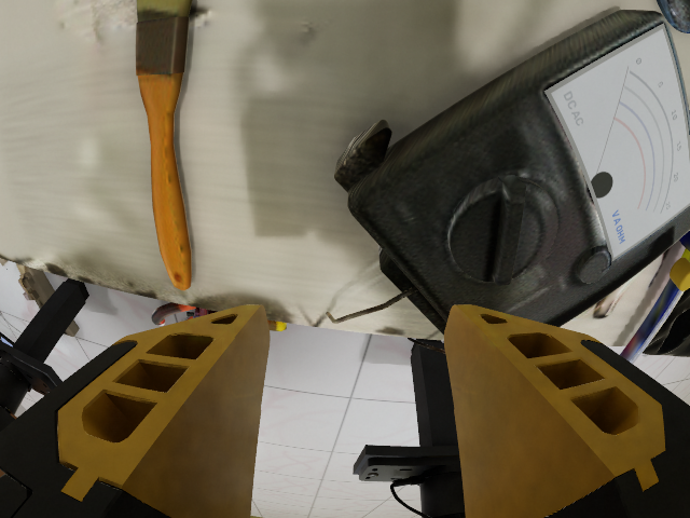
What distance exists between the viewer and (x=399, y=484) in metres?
0.29

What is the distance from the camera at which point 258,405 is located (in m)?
0.07

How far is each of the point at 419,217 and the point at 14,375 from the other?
0.55 m

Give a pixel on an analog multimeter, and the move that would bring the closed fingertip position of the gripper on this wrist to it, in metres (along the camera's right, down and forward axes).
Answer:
[533, 155], offset (0.062, -0.052, 0.011)

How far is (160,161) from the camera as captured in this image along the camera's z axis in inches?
4.96

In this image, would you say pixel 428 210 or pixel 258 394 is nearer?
pixel 258 394

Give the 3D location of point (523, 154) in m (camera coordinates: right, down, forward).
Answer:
(0.061, -0.036, 0.096)

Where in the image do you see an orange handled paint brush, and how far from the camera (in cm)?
(167,48), 9.6 cm

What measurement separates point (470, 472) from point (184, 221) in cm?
15.7

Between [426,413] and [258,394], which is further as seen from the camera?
[426,413]

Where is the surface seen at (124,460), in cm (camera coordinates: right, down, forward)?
(-2.6, 2.4, 2.6)

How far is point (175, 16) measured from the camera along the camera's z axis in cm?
8.9

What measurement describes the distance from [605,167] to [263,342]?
0.447 ft

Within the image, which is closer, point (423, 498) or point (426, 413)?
point (423, 498)

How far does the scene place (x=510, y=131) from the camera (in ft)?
0.30

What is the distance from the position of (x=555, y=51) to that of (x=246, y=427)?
15.7 cm

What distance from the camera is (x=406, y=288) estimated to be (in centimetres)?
14.1

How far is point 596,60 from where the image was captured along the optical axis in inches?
2.80

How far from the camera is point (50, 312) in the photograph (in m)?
0.37
